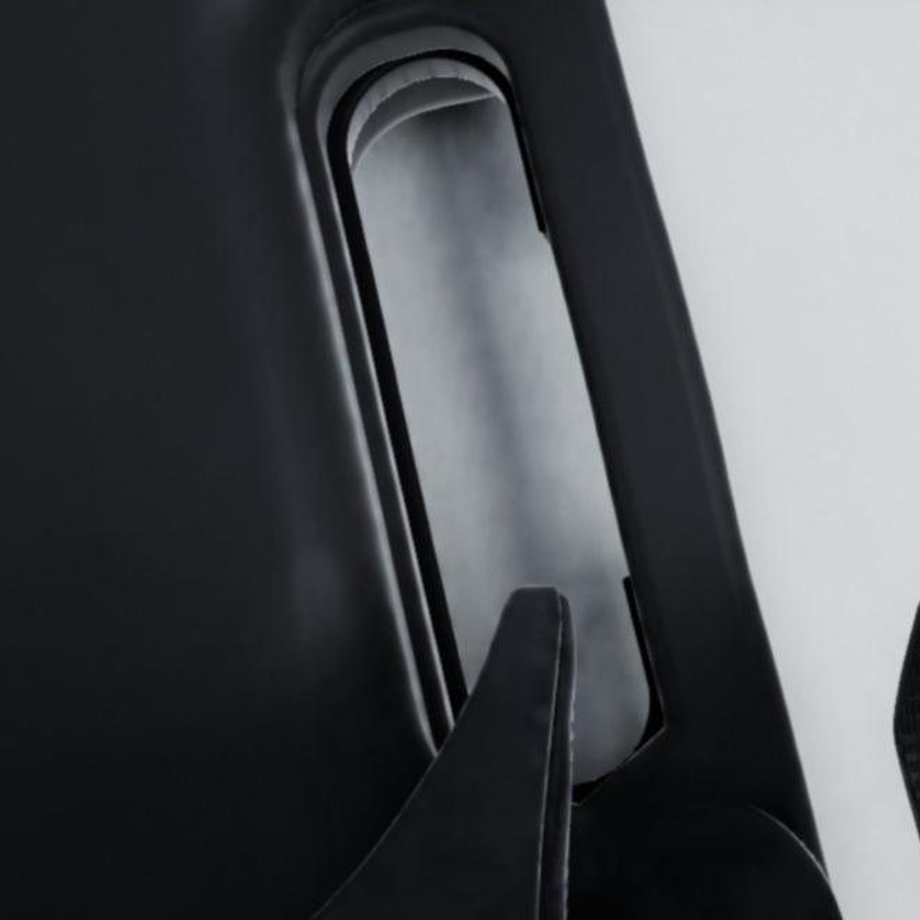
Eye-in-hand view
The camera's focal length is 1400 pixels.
Compute the distance along the gripper's forward axis from the finger tips to pixel (24, 59).
A. 5 cm
B. 7 cm
C. 10 cm
D. 3 cm
A. 5 cm
How far do the fingertips need to slide left or right to match up with pixel (462, 39)?
A. right by 3 cm
B. left by 3 cm
B. left by 3 cm
Camera view: pixel (24, 59) left or right of the gripper?
A. left
B. right
A. left
